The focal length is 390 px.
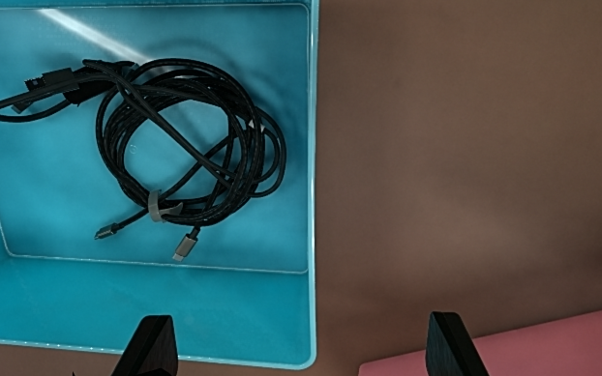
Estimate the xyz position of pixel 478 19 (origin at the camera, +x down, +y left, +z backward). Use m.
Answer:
(-0.116, -0.122, -0.261)

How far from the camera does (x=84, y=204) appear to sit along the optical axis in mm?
346

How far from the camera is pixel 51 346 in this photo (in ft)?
0.91

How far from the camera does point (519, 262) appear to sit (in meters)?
0.32

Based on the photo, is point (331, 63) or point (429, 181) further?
point (429, 181)

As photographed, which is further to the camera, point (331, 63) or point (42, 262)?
point (42, 262)

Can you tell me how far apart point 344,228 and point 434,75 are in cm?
14.0

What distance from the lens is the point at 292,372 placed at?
38.7cm

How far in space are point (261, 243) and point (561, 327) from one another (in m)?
0.26

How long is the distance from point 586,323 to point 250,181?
0.966 feet

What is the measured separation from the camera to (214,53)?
0.29 metres

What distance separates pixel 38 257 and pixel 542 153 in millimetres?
451

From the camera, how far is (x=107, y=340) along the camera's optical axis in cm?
27.7

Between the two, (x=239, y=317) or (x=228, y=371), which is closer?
(x=239, y=317)

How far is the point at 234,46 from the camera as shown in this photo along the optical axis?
0.28 metres

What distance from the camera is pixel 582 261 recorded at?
12.16 inches

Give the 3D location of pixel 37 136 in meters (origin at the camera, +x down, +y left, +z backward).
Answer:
(-0.044, 0.223, -0.329)
